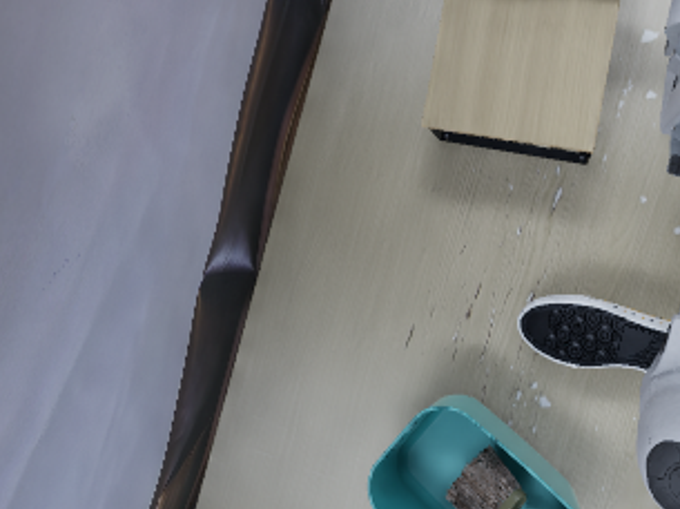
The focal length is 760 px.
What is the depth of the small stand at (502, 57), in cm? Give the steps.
Physical span ≈ 19.8 cm
Edges: (435, 45), (606, 76)
Span in pixels = √((606 - 435)² + (76 - 45)²) = 174 px
Depth = focal length × physical span / span in pixels = 760 × 19.8 / 174 = 86.5 cm
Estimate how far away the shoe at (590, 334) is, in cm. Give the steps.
Physical span ≈ 8.8 cm
Edges: (582, 368), (599, 299)
Span in pixels = √((599 - 582)² + (368 - 299)²) = 71 px
Depth = focal length × physical span / span in pixels = 760 × 8.8 / 71 = 94.2 cm
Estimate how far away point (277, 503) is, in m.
1.08
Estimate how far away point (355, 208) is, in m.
1.08
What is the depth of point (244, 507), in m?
1.09
